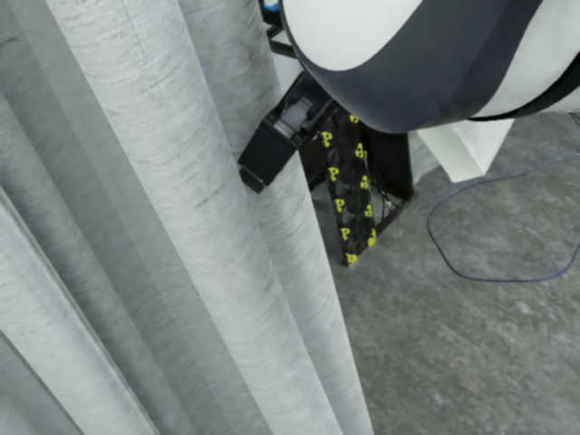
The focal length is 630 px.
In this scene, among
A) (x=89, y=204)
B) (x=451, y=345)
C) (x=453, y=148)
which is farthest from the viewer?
(x=451, y=345)

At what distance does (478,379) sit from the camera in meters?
1.618

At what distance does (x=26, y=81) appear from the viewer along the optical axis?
0.397 m

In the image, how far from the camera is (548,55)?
18.8 centimetres

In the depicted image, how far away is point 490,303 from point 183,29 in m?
1.628

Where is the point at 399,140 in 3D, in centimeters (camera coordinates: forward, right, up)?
(194.5, 33.6, 23.6)

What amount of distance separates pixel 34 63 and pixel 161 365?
296 millimetres

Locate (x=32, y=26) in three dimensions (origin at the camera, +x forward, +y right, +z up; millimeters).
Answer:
(384, -157, 116)

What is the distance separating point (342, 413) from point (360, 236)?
3.905 ft

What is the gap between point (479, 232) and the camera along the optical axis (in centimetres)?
197.2

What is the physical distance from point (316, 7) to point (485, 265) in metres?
1.791

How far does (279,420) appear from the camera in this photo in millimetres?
473

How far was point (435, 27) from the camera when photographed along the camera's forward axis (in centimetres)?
16.7

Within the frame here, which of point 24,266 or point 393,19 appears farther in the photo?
point 24,266

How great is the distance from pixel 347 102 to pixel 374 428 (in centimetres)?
149.0

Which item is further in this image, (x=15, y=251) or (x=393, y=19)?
(x=15, y=251)

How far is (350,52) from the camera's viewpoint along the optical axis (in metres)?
0.186

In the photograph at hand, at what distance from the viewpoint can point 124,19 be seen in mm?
274

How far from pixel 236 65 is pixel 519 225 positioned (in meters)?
1.728

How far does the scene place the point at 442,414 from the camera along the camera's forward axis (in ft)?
5.144

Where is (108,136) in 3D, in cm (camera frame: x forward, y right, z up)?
(44.2, -12.7, 5.7)

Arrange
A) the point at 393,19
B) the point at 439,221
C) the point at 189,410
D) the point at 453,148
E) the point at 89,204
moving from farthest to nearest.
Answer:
the point at 439,221 > the point at 189,410 > the point at 89,204 > the point at 453,148 > the point at 393,19

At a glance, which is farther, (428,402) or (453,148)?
(428,402)
